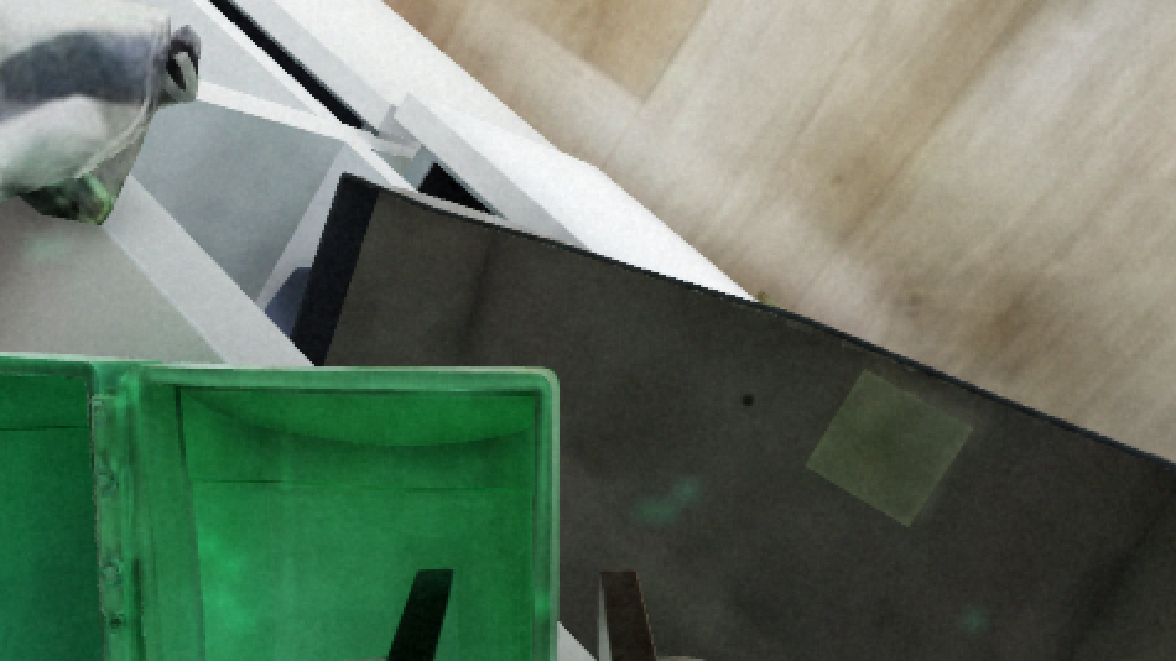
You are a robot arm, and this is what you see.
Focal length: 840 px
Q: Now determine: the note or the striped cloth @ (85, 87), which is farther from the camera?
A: note
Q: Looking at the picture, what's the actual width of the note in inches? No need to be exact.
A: 2
